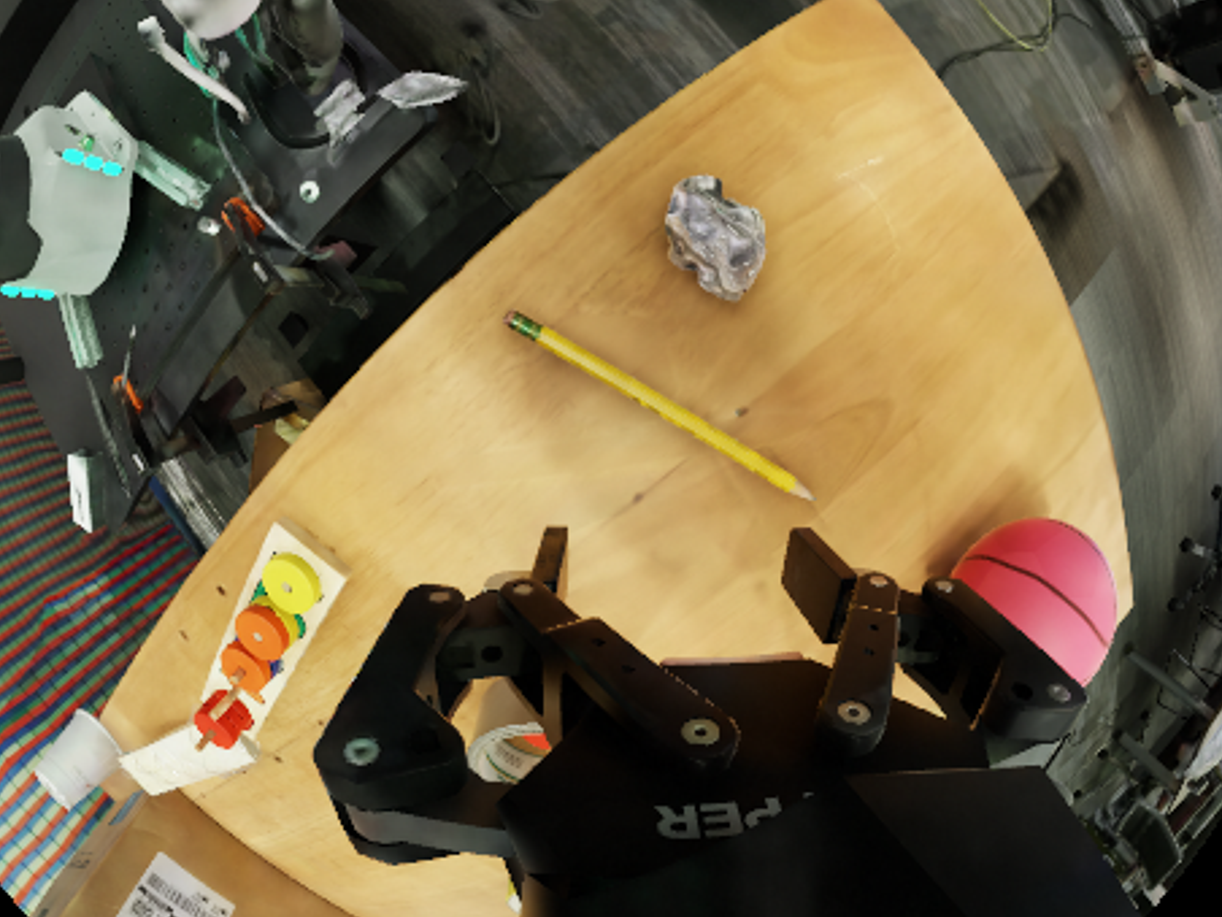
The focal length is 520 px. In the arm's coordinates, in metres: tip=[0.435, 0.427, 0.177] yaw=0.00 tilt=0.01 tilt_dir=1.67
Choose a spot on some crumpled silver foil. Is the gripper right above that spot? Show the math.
Crumpled silver foil: at (728, 242)
Spot straight below the gripper: (648, 463)
Gap right in the image ≈ 0.028 m
Gap up in the image ≈ 0.106 m
Image right, in the arm's axes = (cos(yaw), sin(yaw)) = (cos(0.00), sin(0.00)) = (1.000, 0.000)
Image up, in the arm's axes = (-sin(yaw), cos(yaw)) = (0.000, 1.000)
Move = gap right × image right + gap up × image up = 0.028 × (1.000, 0.000) + 0.106 × (0.000, 1.000) = (0.028, 0.106) m
New position = tip + move = (0.435, 0.427) + (0.028, 0.106) = (0.463, 0.533) m
Distance to move = √(0.028² + 0.106²) = 0.110 m
Lined up (within 0.02 m)? 0.110 ≥ 0.02, so no
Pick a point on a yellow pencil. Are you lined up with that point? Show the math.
Yellow pencil: at (761, 463)
Spot straight below the gripper: (648, 463)
Gap right in the image ≈ 0.056 m
Gap up in the image ≈ 0.003 m
Image right, in the arm's axes = (cos(yaw), sin(yaw)) = (cos(0.00), sin(0.00)) = (1.000, 0.000)
Image up, in the arm's axes = (-sin(yaw), cos(yaw)) = (0.000, 1.000)
Move = gap right × image right + gap up × image up = 0.056 × (1.000, 0.000) + 0.003 × (0.000, 1.000) = (0.056, 0.003) m
New position = tip + move = (0.435, 0.427) + (0.056, 0.003) = (0.491, 0.430) m
Distance to move = √(0.056² + 0.003²) = 0.056 m
Lined up (within 0.02 m)? 0.056 ≥ 0.02, so no
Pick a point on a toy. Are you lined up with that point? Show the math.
Toy: at (258, 677)
Spot straight below the gripper: (648, 463)
Gap right in the image ≈ -0.232 m
Gap up in the image ≈ -0.145 m
Image right, in the arm's axes = (cos(yaw), sin(yaw)) = (cos(0.00), sin(0.00)) = (1.000, 0.000)
Image up, in the arm's axes = (-sin(yaw), cos(yaw)) = (0.000, 1.000)
Move = gap right × image right + gap up × image up = -0.232 × (1.000, 0.000) + (-0.145) × (0.000, 1.000) = (-0.232, -0.145) m
New position = tip + move = (0.435, 0.427) + (-0.232, -0.145) = (0.203, 0.282) m
Distance to move = √((-0.232)² + (-0.145)²) = 0.274 m
Lined up (within 0.02 m)? 0.274 ≥ 0.02, so no
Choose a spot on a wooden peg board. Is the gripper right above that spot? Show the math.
Wooden peg board: at (328, 566)
Spot straight below the gripper: (648, 463)
Gap right in the image ≈ -0.172 m
Gap up in the image ≈ -0.065 m
Image right, in the arm's axes = (cos(yaw), sin(yaw)) = (cos(0.00), sin(0.00)) = (1.000, 0.000)
Image up, in the arm's axes = (-sin(yaw), cos(yaw)) = (0.000, 1.000)
Move = gap right × image right + gap up × image up = -0.172 × (1.000, 0.000) + (-0.065) × (0.000, 1.000) = (-0.172, -0.065) m
New position = tip + move = (0.435, 0.427) + (-0.172, -0.065) = (0.263, 0.362) m
Distance to move = √((-0.172)² + (-0.065)²) = 0.184 m
Lined up (within 0.02 m)? 0.184 ≥ 0.02, so no
